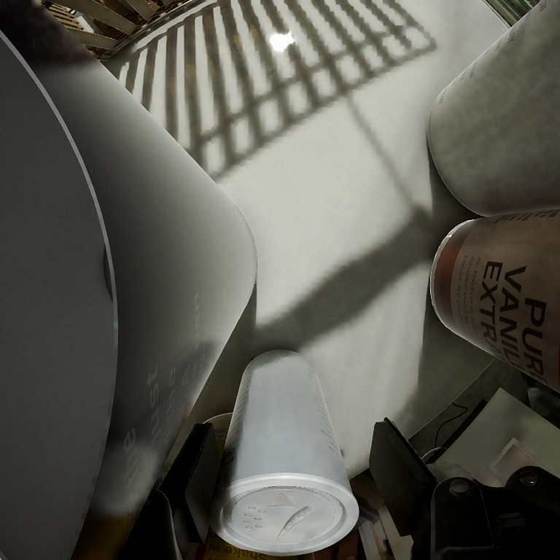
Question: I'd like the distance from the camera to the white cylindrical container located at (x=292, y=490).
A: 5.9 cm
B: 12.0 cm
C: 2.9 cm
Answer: A

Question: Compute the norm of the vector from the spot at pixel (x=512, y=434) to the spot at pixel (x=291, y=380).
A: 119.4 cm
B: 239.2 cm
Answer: A

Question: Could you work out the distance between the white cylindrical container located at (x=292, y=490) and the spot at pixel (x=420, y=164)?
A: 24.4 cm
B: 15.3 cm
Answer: B

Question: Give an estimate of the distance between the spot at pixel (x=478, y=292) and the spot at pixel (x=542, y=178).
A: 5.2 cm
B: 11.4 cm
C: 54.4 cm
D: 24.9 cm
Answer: A

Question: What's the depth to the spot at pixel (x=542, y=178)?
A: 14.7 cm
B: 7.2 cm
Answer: B

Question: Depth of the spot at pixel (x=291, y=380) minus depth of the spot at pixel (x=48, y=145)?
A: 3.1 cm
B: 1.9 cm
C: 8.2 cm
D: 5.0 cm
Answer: D

